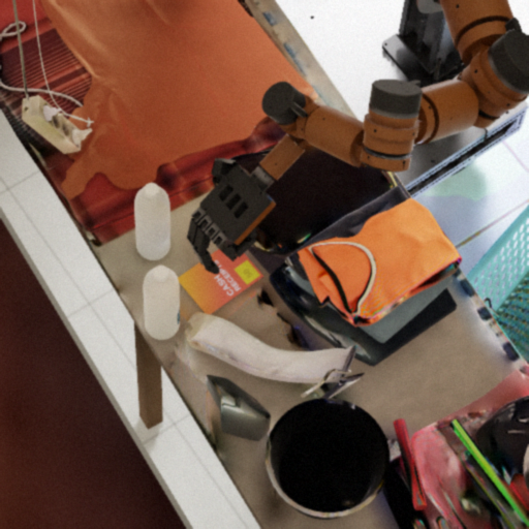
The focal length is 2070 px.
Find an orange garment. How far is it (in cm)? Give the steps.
Location: (379, 251)
Edges: (315, 297), (444, 232)
Span in the image = sqrt((444 - 315)**2 + (297 - 232)**2) = 144 px
True span ~ 31.4 cm
Distance from the camera = focal length * true span / span in the image = 2070 * 31.4 / 144 = 451.4 cm
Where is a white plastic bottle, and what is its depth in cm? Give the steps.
Location: (162, 303)
Edges: (143, 303), (179, 303)
Span in the image = 179 - 143 = 36 px
True span ~ 7.5 cm
Distance from the camera = focal length * true span / span in the image = 2070 * 7.5 / 36 = 431.2 cm
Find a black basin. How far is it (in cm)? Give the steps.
Location: (334, 468)
Edges: (284, 414), (370, 501)
Span in the image = sqrt((370 - 284)**2 + (501 - 414)**2) = 122 px
True span ~ 25.5 cm
Distance from the camera = focal length * true span / span in the image = 2070 * 25.5 / 122 = 432.7 cm
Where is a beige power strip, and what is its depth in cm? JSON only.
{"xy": [48, 116], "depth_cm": 449.0}
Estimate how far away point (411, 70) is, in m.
5.239
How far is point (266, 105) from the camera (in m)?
4.133
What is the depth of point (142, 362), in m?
4.851
